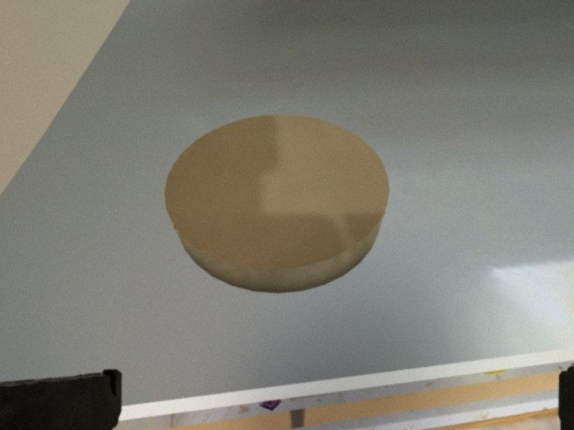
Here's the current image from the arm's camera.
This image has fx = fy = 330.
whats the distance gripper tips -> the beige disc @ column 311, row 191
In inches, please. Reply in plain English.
The separation between the fingertips and the beige disc @ column 311, row 191 measures 3.7 in.

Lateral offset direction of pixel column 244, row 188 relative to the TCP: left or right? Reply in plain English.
Aligning the TCP with pixel column 244, row 188 requires a shift to the left.

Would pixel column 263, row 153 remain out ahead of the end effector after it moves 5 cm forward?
Yep.

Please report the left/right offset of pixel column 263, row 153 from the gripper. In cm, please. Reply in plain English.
The sideways correction needed to align the end effector with pixel column 263, row 153 is 2.4 cm left.

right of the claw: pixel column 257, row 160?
Nope.

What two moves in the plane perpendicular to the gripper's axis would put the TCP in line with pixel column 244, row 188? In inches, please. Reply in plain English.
The in-plane displacement from the gripper axis to pixel column 244, row 188 amounts to 1.2 in left and 2.0 in up.

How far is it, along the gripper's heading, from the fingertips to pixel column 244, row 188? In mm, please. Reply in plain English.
The fingertips would draw level with pixel column 244, row 188 after a forward move of 81 mm.

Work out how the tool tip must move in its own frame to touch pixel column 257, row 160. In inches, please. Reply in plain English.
The hand-frame displacement from the fingertips to pixel column 257, row 160 is 1.1 in left, 2.5 in up and 3.7 in forward.

